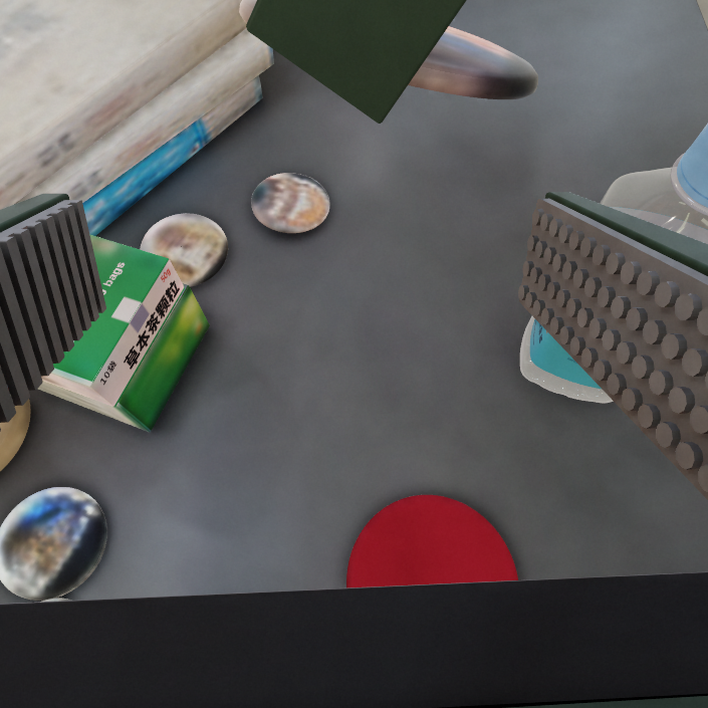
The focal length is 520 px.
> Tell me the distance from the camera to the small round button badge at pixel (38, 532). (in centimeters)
Around 27.1 cm
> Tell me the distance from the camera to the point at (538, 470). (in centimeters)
Around 29.4 cm
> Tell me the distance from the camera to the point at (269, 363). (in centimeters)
Around 32.4 cm
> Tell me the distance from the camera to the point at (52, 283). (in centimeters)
Around 8.3 cm
